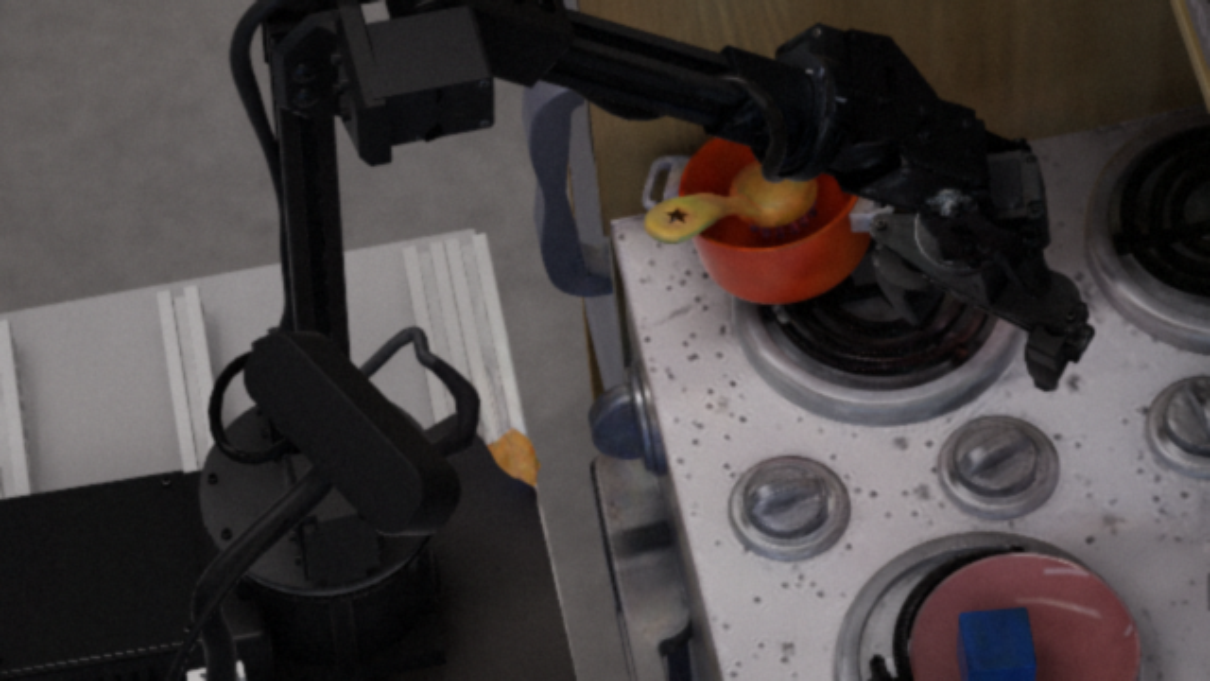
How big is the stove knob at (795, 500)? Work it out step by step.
Real size ≈ 3.7 cm
Edge pixels: (743, 500), (827, 500)
Size in pixels = 827 - 743 = 84 px
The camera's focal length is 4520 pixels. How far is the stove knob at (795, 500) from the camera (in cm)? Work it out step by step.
Depth = focal length · real size / size in pixels = 4520 · 3.7 / 84 = 199.1 cm
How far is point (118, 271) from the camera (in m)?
2.868
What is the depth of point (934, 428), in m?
2.035
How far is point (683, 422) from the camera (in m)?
2.045
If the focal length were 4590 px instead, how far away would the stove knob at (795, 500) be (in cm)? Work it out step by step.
Depth = focal length · real size / size in pixels = 4590 · 3.7 / 84 = 202.2 cm
